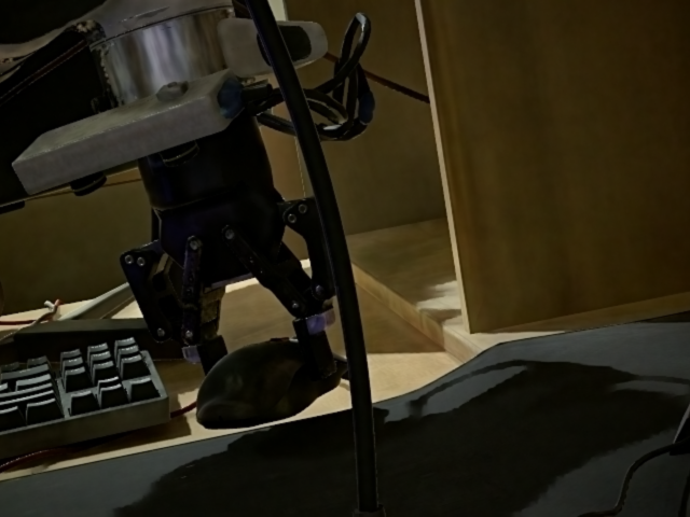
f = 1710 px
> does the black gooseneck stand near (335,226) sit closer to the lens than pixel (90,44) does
Yes.
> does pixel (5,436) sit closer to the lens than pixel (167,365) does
Yes.
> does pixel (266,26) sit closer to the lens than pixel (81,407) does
Yes.
